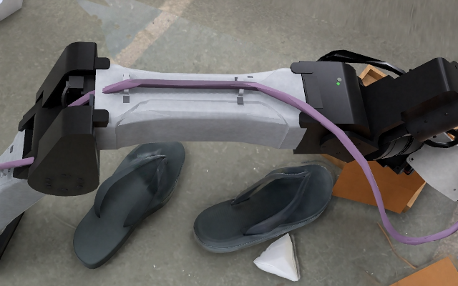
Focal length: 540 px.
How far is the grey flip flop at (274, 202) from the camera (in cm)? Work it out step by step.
Physical size ≈ 24.8 cm
Edges: (194, 236), (333, 179)
Size in pixels = √((333 − 194)² + (236 − 179)²) = 150 px
Depth = focal length × physical size ÷ size in pixels = 540 × 24.8 ÷ 150 = 89.3 cm
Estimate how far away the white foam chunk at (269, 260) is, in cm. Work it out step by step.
Physical size ≈ 6.1 cm
Edges: (254, 263), (294, 256)
Size in pixels = √((294 − 254)² + (263 − 256)²) = 41 px
Depth = focal length × physical size ÷ size in pixels = 540 × 6.1 ÷ 41 = 80.3 cm
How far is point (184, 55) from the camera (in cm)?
100.8
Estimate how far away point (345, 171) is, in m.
0.848
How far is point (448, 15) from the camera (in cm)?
114.0
